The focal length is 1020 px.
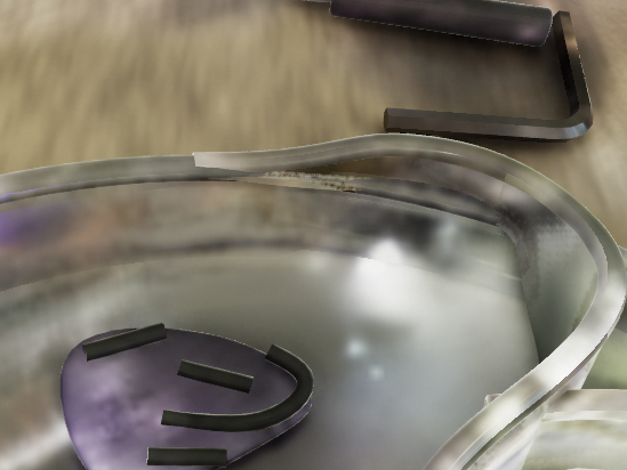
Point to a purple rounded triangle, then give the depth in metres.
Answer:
[119, 416], 0.197 metres

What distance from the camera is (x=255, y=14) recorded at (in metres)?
0.341

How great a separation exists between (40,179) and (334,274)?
0.217 ft

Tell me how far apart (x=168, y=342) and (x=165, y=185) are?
33 mm

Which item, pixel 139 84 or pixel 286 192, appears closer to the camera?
pixel 286 192

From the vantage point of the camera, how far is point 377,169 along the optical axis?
22.1cm

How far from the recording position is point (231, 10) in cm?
34.0

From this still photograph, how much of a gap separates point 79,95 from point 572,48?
158 mm

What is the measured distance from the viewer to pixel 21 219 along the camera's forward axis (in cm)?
20.2

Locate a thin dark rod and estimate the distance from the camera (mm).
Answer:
(423, 126), 300 mm

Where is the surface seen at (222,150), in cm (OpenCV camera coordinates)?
(-2.6, -2.4, 28.8)

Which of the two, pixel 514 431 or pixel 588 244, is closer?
pixel 514 431

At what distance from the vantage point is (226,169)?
21.5cm

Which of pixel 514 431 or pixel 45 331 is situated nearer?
pixel 514 431

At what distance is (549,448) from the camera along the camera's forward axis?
18.7 centimetres

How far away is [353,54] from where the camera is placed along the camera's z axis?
0.331m

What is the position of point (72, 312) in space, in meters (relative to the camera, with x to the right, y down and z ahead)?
(-0.049, 0.016, 0.208)

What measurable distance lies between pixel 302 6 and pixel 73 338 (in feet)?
0.585

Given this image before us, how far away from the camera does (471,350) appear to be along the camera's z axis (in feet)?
0.727
